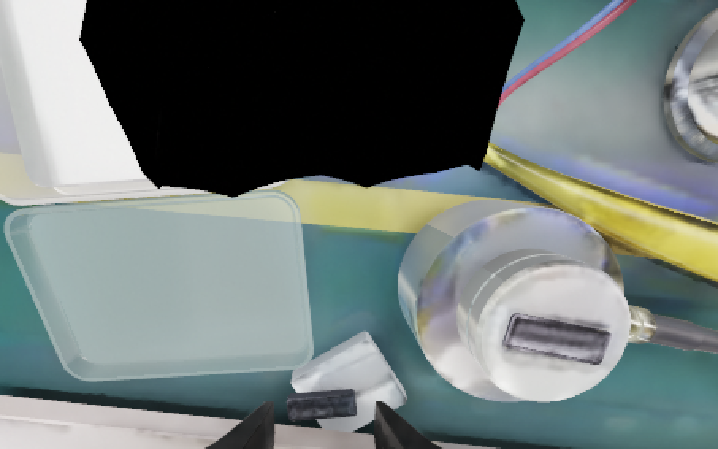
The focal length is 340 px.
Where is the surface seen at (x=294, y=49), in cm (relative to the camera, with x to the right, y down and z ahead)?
(-0.4, -0.9, 1.9)

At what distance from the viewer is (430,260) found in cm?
9.9

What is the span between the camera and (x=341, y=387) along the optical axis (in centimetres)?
12.2

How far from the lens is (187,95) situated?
17mm

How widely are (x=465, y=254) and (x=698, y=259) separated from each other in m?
0.089

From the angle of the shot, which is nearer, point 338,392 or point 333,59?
point 333,59

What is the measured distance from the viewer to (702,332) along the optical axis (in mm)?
120

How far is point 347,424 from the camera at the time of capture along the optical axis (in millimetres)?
124

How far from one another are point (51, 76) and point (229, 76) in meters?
0.113

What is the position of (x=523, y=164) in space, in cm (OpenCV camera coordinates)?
(5.2, -1.9, 11.6)

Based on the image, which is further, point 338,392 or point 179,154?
point 338,392

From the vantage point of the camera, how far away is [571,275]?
0.279 ft

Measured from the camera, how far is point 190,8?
16mm

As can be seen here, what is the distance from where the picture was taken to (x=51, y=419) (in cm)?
10.1

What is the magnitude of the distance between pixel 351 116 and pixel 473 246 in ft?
0.280

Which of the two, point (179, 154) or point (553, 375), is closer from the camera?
point (179, 154)

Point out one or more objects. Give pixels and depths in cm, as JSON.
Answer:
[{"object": "silver stepped cylinder", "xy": [522, 256], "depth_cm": 9.2}]

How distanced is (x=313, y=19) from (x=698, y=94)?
0.148 m
